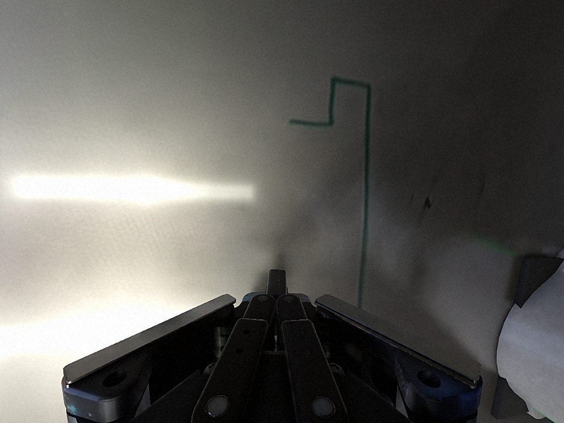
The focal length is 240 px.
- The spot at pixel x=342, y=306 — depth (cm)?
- 10.4 centimetres or so.
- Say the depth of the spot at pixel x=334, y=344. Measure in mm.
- It's about 103 millimetres away.
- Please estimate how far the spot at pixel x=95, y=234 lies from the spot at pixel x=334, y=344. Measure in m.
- Close to 0.141 metres.
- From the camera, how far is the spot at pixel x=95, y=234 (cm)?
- That's 13.8 centimetres.
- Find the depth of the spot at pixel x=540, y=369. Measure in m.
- I'd say 0.209 metres.
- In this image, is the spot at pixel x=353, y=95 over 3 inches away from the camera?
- yep
